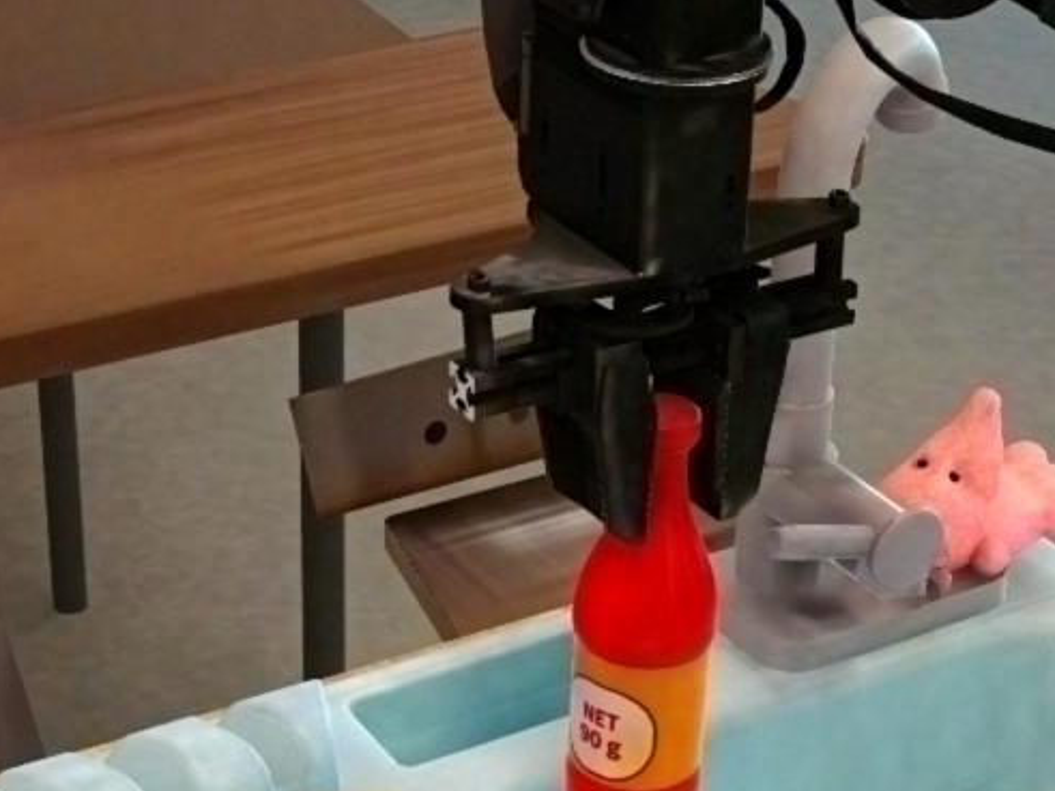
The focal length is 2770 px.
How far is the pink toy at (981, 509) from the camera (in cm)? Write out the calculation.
Real size ~ 4.2 cm
Endpoints: (925, 443), (1018, 553)
Apparent size = sqrt((1018 - 925)**2 + (553 - 443)**2) = 144 px
Distance from the camera = focal length * real size / apparent size = 2770 * 4.2 / 144 = 80.8 cm
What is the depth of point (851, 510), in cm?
74.1
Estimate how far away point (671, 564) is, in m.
0.617
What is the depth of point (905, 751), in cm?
78.9
